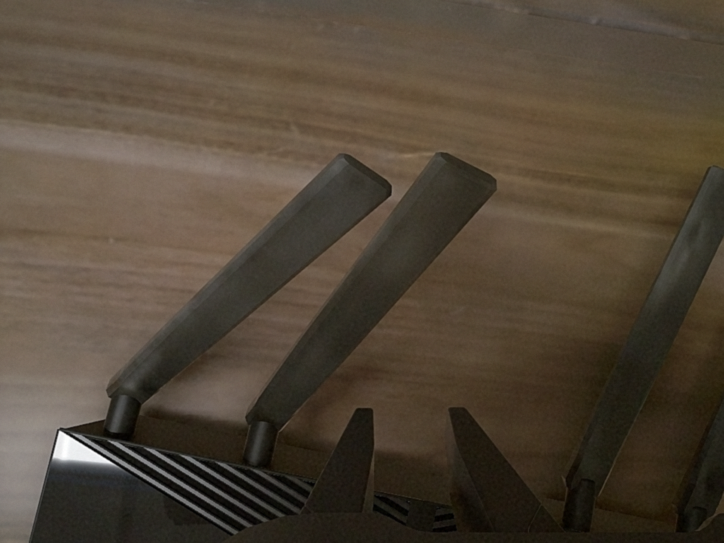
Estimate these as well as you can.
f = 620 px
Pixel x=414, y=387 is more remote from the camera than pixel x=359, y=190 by 4.7 in.
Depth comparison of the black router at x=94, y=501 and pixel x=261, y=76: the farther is pixel x=261, y=76.
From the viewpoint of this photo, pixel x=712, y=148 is 11.7 in away.
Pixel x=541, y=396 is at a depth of 10.7 in.
